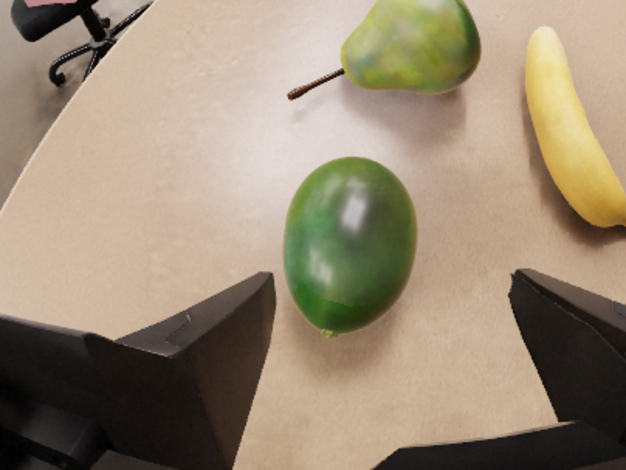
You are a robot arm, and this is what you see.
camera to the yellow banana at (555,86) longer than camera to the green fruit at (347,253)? Yep.
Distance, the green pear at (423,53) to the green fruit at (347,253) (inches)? 4.3 inches.
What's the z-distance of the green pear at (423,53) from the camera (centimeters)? 17.2 centimeters.
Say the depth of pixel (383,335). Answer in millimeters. 187 millimeters.
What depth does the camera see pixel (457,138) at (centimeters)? 21.5 centimeters.
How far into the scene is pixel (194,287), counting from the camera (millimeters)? 194 millimeters.
